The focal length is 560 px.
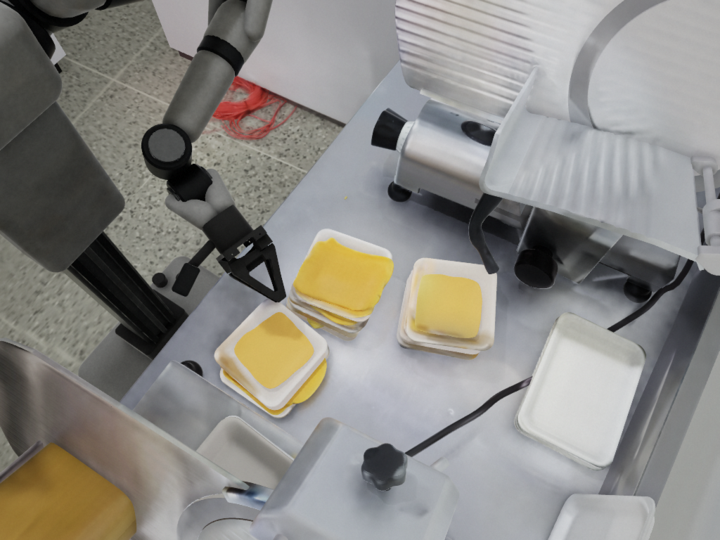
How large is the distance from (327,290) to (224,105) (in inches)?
60.67

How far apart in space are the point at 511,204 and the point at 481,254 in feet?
0.35

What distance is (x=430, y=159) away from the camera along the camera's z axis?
35.71 inches

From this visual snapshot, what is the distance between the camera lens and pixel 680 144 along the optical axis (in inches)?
31.88

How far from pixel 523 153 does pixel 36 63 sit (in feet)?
1.98

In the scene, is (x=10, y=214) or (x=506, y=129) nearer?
(x=506, y=129)

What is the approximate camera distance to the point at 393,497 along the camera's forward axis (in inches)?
16.38

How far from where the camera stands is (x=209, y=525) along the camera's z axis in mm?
517

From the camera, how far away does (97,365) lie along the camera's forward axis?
1606mm

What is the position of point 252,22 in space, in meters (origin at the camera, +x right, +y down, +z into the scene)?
(-0.150, -0.345, 0.784)

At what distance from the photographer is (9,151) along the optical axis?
2.320 feet

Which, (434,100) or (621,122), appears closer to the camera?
(621,122)

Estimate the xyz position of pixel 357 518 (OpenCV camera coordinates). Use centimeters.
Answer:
(-0.2, 17.5, 39.7)

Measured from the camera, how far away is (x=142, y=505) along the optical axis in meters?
0.57

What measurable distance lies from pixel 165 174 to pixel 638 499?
715 mm

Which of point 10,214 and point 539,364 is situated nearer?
point 10,214

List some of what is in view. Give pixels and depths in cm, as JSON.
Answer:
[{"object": "red twine", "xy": [256, 94], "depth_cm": 219.8}, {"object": "large foam tray", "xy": [581, 382], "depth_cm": 85.1}, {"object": "cheese tray", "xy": [468, 310], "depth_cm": 84.1}]

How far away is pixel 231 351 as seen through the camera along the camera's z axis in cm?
86.2
